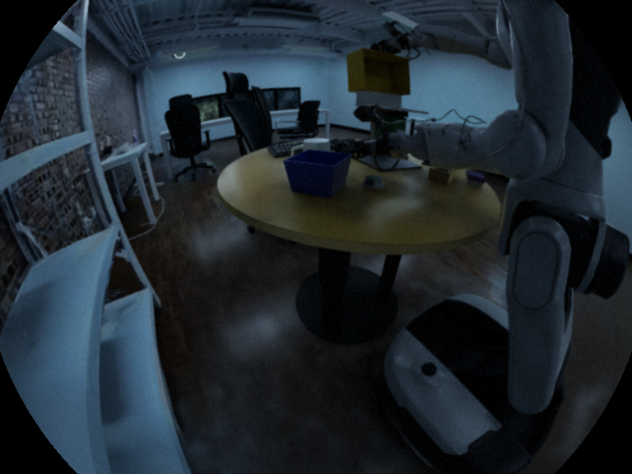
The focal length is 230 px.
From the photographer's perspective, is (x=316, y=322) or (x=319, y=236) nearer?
(x=319, y=236)

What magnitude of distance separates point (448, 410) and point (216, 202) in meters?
2.488

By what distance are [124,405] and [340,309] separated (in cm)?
98.7

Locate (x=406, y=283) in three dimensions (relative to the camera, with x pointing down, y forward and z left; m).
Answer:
(0.282, 1.313, -0.551)

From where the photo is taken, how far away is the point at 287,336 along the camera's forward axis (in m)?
1.036

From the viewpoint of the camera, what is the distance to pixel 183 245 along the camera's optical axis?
64.79 inches

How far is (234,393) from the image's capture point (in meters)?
0.774

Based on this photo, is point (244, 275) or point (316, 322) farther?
point (244, 275)

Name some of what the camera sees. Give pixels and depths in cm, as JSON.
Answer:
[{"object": "waste bin", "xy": [330, 171], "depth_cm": 49.1}, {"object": "office chair", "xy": [253, 132], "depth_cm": 153.1}, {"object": "white shelving rack", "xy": [98, 346], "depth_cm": 35.7}]

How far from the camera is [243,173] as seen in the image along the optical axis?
2.369 feet

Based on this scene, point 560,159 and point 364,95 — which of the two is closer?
point 560,159

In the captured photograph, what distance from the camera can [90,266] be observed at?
21.47 inches

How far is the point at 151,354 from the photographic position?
697 mm

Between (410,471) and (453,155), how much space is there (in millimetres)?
1016

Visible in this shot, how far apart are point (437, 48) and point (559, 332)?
1.017 metres

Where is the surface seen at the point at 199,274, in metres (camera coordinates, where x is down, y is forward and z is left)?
(0.246, 1.381, 0.766)

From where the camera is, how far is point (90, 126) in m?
0.546

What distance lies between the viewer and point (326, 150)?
671mm
